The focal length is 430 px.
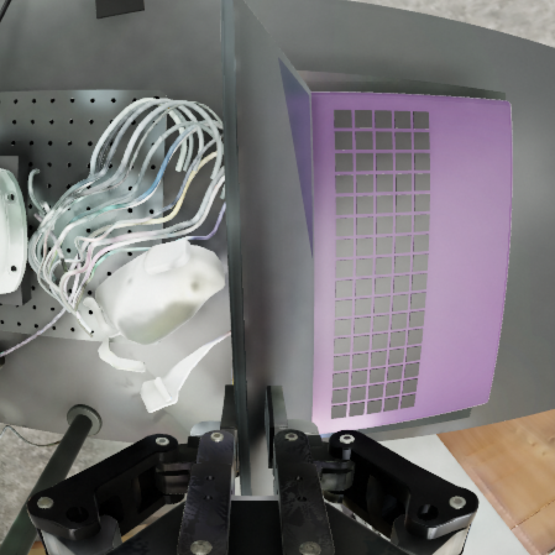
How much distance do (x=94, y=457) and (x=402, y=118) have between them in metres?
1.659

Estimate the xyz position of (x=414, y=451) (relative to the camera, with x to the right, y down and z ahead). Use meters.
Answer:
(0.444, 0.577, 1.290)

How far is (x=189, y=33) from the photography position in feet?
1.417

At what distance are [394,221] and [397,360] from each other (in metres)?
0.140

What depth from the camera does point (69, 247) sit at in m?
0.469

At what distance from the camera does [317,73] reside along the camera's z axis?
0.377 meters

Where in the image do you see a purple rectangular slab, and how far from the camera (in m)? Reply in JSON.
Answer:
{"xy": [399, 181], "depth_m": 0.371}

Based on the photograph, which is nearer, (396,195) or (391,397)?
(396,195)

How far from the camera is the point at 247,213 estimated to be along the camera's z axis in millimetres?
146

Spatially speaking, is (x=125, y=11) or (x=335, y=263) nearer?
(x=335, y=263)

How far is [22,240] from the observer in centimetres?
40.8

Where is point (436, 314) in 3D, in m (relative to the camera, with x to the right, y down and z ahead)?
(0.159, 0.041, 0.414)

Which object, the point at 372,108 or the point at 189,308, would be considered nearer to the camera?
the point at 372,108

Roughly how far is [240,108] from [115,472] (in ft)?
0.405

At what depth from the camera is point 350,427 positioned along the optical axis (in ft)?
1.432

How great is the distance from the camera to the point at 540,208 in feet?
1.798

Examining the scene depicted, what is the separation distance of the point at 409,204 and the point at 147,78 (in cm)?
32.1

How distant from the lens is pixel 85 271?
18.87 inches
